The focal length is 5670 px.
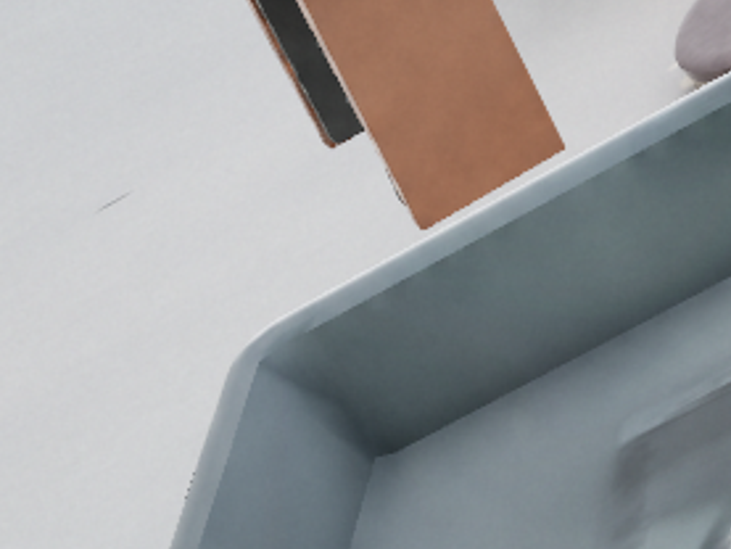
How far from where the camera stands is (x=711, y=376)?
3.262 ft

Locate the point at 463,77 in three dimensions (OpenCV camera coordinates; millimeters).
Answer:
(15, -31, 897)

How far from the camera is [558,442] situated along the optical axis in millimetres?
1013

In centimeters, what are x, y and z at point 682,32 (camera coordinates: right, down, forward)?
(7.0, -5.3, 125.2)

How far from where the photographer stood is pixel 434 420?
105.0cm

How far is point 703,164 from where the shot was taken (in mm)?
1015

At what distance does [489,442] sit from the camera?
103.2cm

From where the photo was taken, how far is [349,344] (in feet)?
3.44

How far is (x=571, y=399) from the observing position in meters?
1.02

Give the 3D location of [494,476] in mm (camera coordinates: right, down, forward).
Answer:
(23, 36, 1019)

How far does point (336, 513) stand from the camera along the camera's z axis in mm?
1036

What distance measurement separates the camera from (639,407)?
3.290ft
